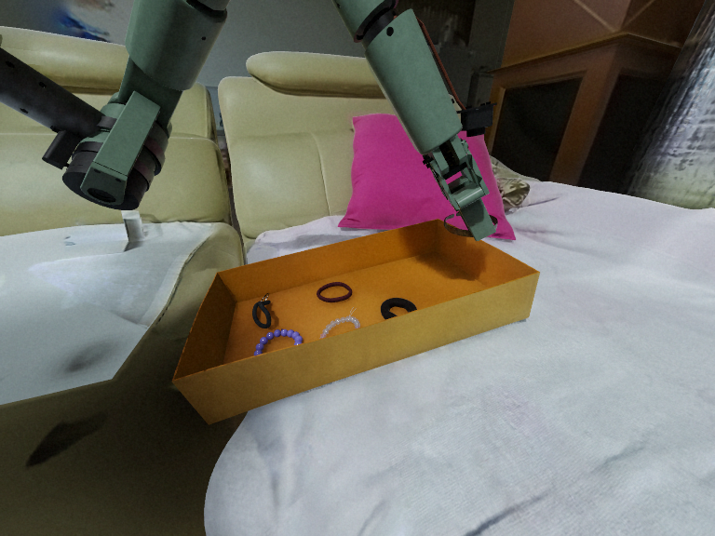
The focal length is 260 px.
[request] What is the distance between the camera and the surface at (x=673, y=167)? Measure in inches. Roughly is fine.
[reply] 30
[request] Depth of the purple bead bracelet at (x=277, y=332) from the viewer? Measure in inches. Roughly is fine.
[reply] 13
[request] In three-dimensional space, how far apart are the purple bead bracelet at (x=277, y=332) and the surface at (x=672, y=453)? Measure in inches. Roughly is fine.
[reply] 14
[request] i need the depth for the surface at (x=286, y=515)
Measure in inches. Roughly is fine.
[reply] 7
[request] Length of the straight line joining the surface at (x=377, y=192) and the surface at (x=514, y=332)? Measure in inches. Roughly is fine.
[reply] 17
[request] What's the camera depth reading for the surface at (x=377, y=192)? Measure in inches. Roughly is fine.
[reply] 24
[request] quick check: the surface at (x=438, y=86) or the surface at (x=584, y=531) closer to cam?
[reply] surface at (x=584, y=531)
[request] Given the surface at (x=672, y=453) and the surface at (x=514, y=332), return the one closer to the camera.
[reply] surface at (x=672, y=453)
